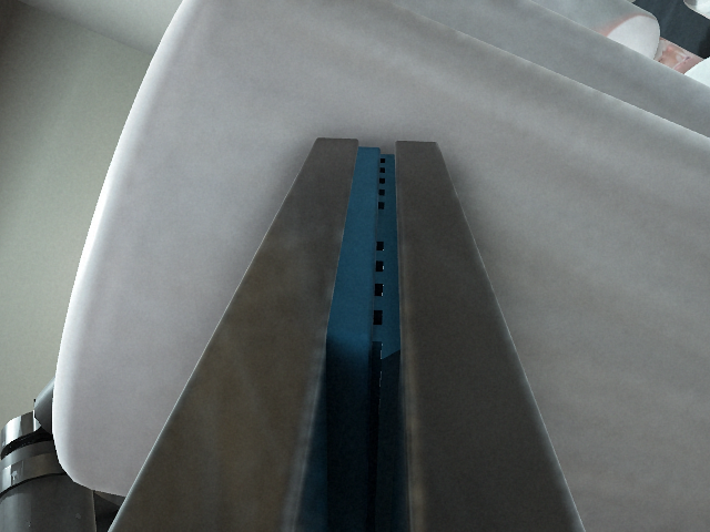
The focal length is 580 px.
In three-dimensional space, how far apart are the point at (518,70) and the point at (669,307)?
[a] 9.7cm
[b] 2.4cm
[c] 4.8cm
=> [c] 4.8cm
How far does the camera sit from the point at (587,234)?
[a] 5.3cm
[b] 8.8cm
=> [b] 8.8cm
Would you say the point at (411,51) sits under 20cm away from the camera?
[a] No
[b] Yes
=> [b] Yes
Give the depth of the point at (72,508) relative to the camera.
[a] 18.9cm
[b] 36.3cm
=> [b] 36.3cm
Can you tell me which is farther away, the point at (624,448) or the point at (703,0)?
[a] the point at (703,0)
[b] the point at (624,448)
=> [a] the point at (703,0)
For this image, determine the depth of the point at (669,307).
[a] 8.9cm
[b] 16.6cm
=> [a] 8.9cm
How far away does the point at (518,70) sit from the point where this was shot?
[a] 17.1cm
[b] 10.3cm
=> [b] 10.3cm
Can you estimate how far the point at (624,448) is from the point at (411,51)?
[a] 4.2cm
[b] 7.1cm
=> [b] 7.1cm
